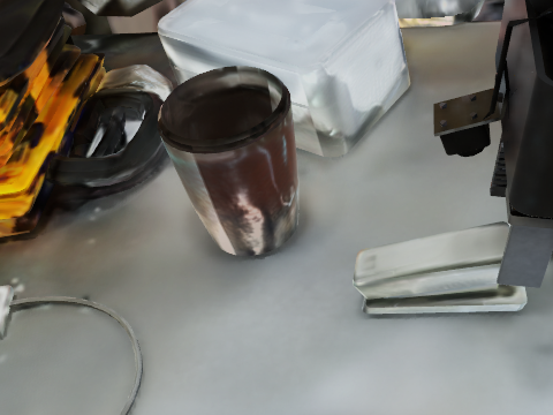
Input: Depth estimate for the stapler at x=442, y=280, please. Give it in mm. Answer in a sentence.
Output: The range from the camera to the stapler at x=442, y=280 is 545 millimeters.
Input: Depth estimate for the cup at x=241, y=179, please. Give it in mm. Answer in a sentence.
Output: The range from the camera to the cup at x=241, y=179 is 583 millimeters.
Input: Depth estimate for the point at x=364, y=27, please. Give it in mm. Answer in a sentence.
Output: The range from the camera to the point at x=364, y=27 is 681 millimeters.
Input: Depth estimate for the point at x=550, y=161, please. Give it in mm. Answer in a sentence.
Output: The range from the camera to the point at x=550, y=161 is 396 millimeters.
